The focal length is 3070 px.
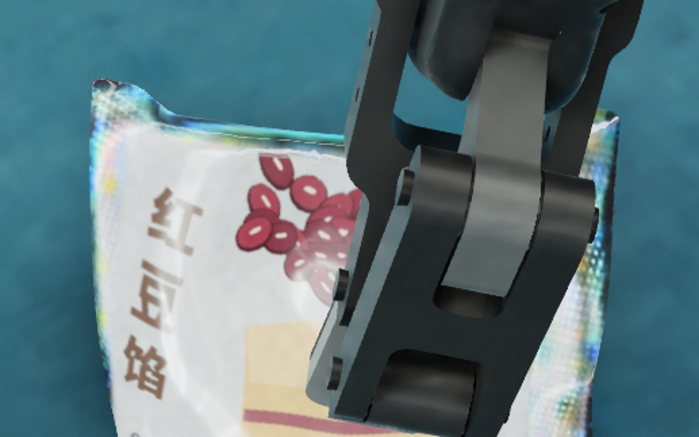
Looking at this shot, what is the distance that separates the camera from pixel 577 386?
563 millimetres

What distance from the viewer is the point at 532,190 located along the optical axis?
0.41 m

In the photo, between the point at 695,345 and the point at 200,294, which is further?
the point at 695,345

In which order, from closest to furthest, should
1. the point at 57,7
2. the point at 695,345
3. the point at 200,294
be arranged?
the point at 200,294
the point at 695,345
the point at 57,7

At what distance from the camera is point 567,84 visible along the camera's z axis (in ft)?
1.39

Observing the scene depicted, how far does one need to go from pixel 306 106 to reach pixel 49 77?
0.177 feet

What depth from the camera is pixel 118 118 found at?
58.4 cm

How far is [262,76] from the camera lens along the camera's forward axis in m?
0.64

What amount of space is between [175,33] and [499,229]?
0.25 meters

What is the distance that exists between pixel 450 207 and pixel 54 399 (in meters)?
0.21

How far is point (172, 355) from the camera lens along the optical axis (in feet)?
1.87

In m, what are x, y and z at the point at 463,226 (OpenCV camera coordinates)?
(0.015, 0.001, 0.408)

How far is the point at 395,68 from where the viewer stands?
1.458ft

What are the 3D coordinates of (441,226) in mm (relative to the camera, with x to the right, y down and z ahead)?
(12, 1, 407)

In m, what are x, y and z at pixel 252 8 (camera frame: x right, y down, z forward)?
(-0.021, -0.044, 0.649)

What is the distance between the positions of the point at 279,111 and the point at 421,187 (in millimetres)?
233

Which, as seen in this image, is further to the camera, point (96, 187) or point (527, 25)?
point (96, 187)

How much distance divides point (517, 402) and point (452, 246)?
0.15m

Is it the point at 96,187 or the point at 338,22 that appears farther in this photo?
the point at 338,22

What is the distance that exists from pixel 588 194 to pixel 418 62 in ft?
0.15

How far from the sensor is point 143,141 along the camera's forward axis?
1.899ft

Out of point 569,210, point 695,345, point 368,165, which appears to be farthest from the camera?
point 695,345

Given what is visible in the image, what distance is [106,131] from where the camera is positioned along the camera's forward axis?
1.915 ft
